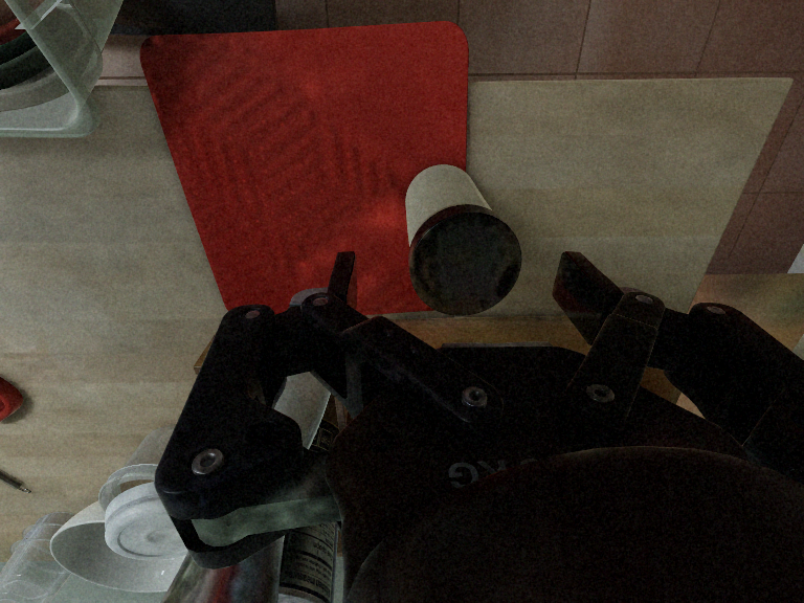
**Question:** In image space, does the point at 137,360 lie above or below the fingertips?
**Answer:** below

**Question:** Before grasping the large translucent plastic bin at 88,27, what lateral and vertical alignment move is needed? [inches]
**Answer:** left 7.4 inches; up 3.7 inches

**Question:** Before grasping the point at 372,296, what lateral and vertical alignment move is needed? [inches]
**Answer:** left 1.7 inches; down 3.0 inches

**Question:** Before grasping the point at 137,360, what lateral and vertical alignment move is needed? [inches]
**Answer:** left 9.7 inches; down 5.5 inches

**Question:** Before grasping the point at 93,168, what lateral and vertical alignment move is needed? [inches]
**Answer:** left 8.6 inches; up 0.8 inches

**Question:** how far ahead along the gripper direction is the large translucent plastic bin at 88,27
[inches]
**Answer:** 4.1 inches

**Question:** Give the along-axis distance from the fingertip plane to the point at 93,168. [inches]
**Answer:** 4.2 inches

